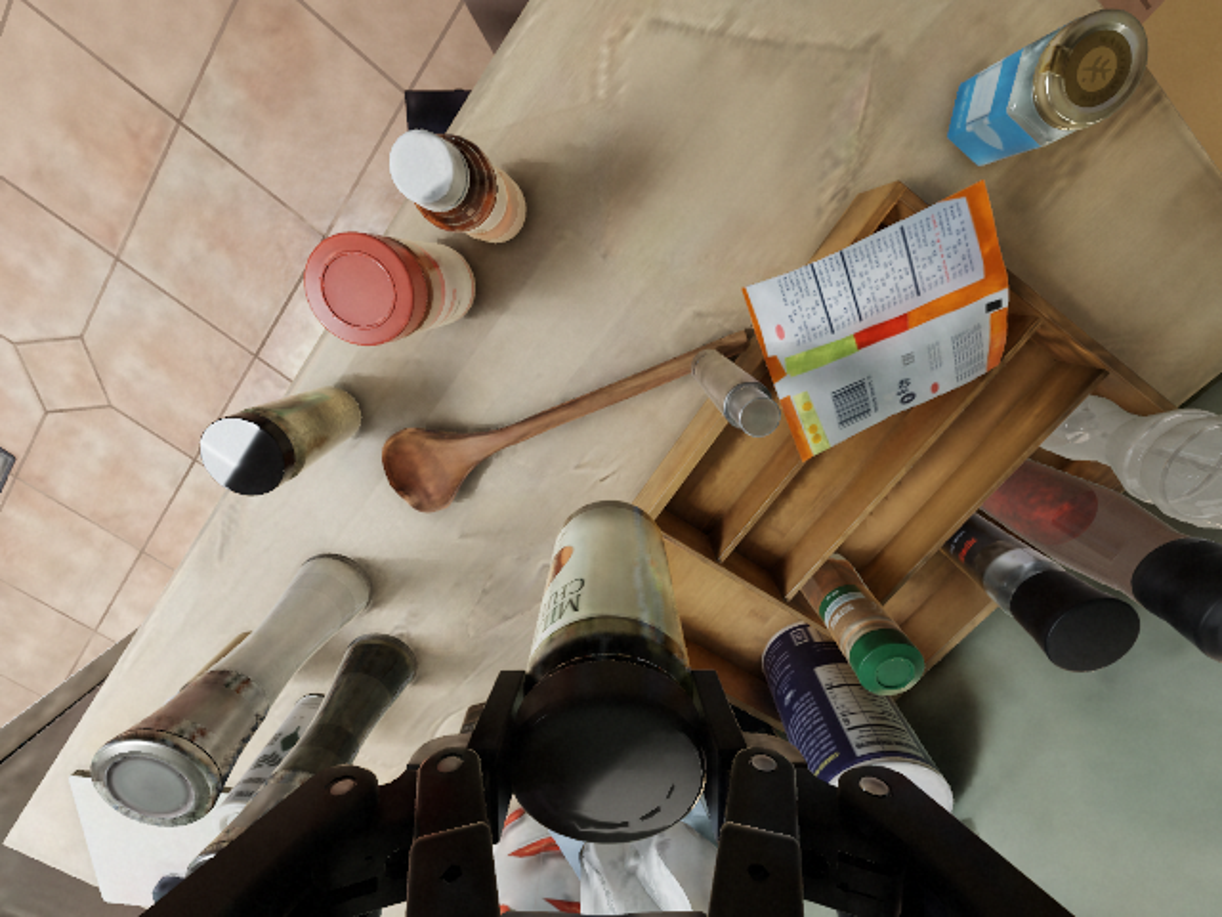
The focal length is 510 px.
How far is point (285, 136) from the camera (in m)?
1.142
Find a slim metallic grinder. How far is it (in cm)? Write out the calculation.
Pixel: (722, 384)
Edge pixels: (718, 409), (751, 376)
Span in pixels = √((751 − 718)² + (409 − 376)²) = 47 px
Actual span ≈ 2.3 cm
Depth = focal length × actual span / span in pixels = 510 × 2.3 / 47 = 25.0 cm
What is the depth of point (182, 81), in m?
1.109
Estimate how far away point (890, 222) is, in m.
0.335
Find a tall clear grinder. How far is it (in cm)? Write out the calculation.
Pixel: (1070, 532)
Edge pixels: (1101, 582), (1147, 510)
Span in pixels = √((1147 − 1101)² + (582 − 510)²) = 85 px
Actual span ≈ 4.9 cm
Depth = focal length × actual span / span in pixels = 510 × 4.9 / 85 = 29.4 cm
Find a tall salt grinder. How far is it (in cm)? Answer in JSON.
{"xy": [195, 744], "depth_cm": 27.3}
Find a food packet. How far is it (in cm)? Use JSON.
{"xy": [919, 283], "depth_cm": 28.8}
